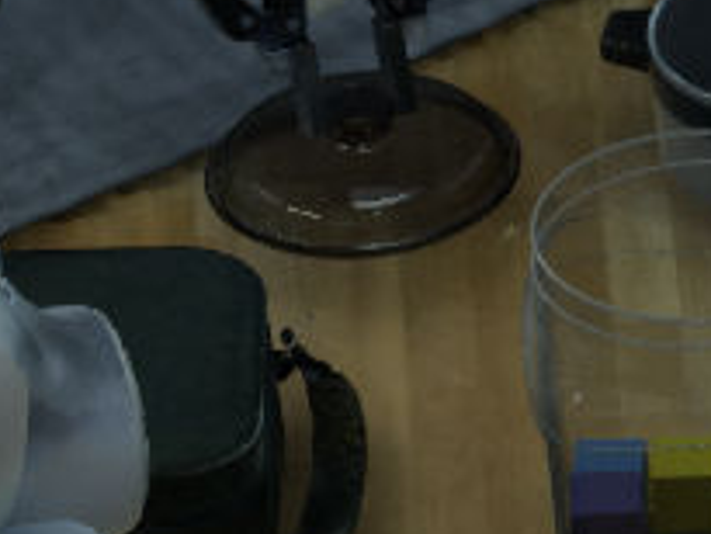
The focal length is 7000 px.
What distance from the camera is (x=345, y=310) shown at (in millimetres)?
2741

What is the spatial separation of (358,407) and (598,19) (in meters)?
0.319

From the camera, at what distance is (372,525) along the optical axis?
2.622 m

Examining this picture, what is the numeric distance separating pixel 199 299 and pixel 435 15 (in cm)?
31.4

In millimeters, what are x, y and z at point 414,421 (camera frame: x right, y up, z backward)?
(23, -59, -2675)

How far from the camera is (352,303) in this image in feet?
9.003

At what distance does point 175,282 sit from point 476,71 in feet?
0.932

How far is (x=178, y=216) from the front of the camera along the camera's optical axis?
280.4 centimetres

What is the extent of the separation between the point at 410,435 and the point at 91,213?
0.209 metres

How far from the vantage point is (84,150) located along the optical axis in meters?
2.834

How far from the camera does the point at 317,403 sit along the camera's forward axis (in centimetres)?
264.7

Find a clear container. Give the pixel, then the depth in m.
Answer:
(636, 331), 2.398 m

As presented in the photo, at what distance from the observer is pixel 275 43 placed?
272.8 centimetres

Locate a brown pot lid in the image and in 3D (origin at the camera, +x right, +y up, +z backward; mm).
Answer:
(400, 192), at (18, 29, -2723)

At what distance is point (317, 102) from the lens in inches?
107.60

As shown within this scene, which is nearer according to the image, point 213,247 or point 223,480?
point 223,480

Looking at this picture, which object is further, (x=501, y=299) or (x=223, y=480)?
(x=501, y=299)

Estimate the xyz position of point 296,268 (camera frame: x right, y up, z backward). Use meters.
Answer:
(-0.023, -0.001, -2.767)
